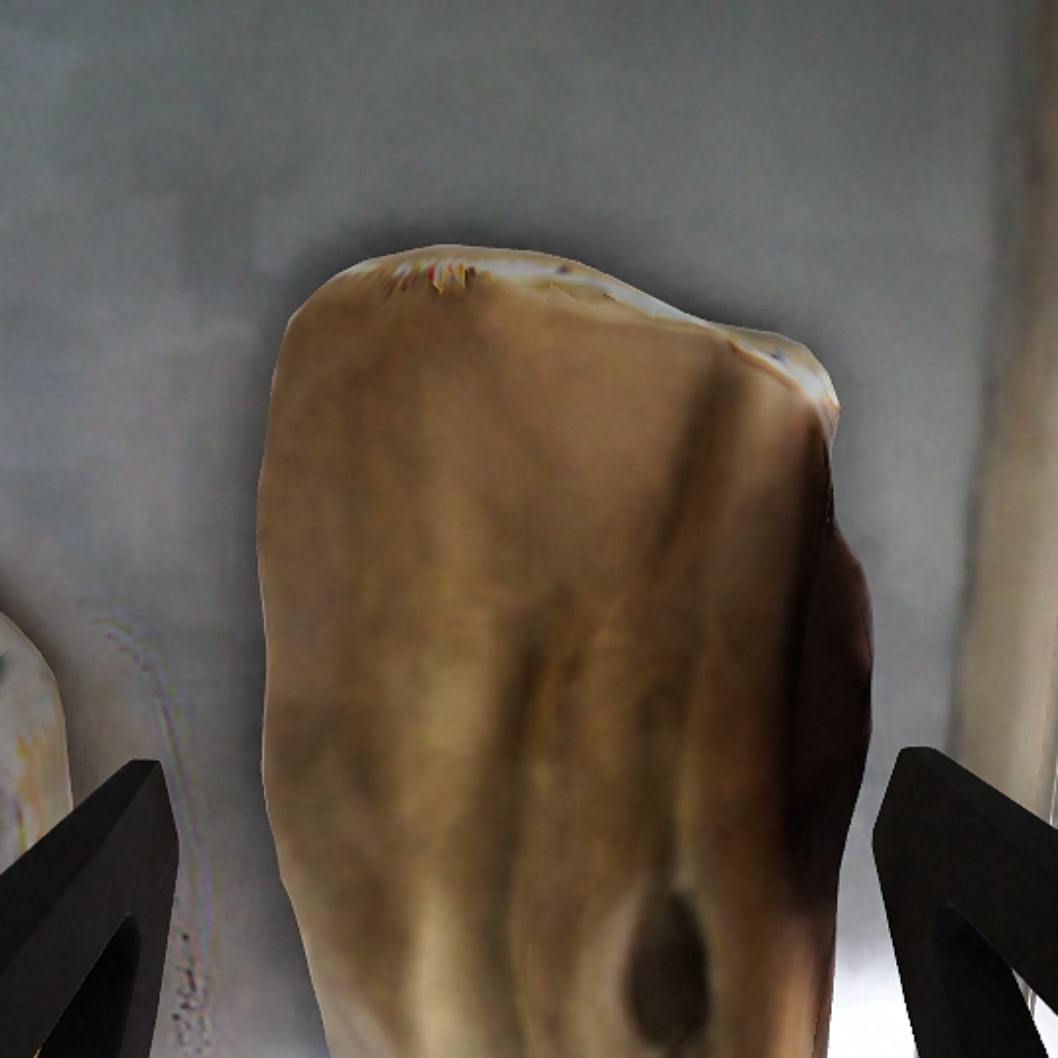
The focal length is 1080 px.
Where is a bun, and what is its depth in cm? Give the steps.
Location: (485, 682)
Edges: (266, 687), (864, 768)
Apparent span = √((864 − 266)² + (768 − 687)²) = 603 px
Actual span ≈ 6.0 cm
Distance = focal length × actual span / apparent span = 1080 × 6.0 / 603 = 10.7 cm
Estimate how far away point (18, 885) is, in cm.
8.3
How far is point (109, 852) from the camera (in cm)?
9.2
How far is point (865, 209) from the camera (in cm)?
12.6
